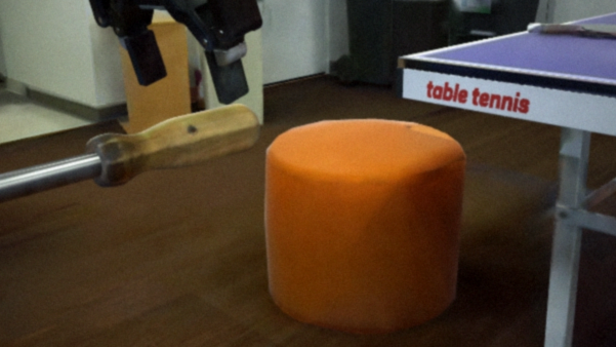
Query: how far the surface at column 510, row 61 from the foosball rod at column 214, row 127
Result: Roughly 0.86 m.
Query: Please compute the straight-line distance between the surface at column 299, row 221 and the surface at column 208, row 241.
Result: Roughly 0.66 m.
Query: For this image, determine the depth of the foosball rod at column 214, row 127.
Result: Roughly 0.43 m.
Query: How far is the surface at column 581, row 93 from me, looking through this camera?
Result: Roughly 0.98 m.
